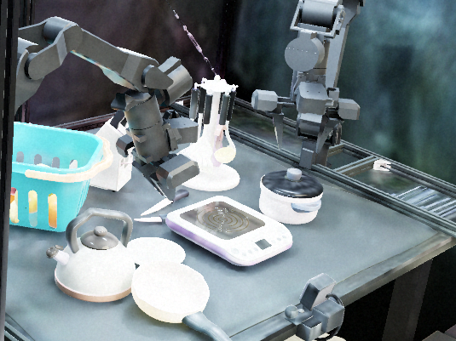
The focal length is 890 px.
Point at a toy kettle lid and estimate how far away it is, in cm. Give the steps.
Location: (105, 239)
Opposite edges: (80, 238), (117, 238)
Span in the image = 117 - 80 = 37 px
Real span ~ 5.6 cm
Depth = focal length * real span / span in the image = 890 * 5.6 / 37 = 134.7 cm
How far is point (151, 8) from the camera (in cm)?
199.4
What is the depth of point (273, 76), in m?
2.138
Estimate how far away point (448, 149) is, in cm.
186.8
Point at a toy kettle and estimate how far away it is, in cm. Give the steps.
Location: (101, 275)
Opposite edges: (87, 209), (93, 301)
Span in the image = sqrt((93 - 87)**2 + (301 - 209)**2) = 92 px
Real span ~ 13.5 cm
Depth = focal length * real span / span in the image = 890 * 13.5 / 92 = 130.6 cm
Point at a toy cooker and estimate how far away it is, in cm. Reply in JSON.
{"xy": [231, 231], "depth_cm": 148.4}
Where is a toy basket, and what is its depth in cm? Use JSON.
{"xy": [72, 190], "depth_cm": 143.8}
